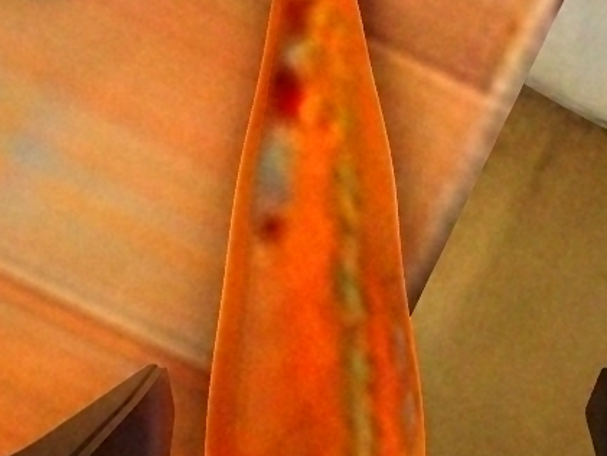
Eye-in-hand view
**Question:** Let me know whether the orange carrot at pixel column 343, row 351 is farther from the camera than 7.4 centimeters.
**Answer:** yes

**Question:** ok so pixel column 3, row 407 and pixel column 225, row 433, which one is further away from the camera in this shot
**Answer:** pixel column 3, row 407

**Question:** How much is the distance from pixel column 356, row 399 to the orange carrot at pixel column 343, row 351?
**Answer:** 0.6 centimeters

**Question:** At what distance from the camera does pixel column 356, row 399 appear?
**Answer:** 11.0 centimeters

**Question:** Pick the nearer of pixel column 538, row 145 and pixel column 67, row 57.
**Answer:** pixel column 67, row 57

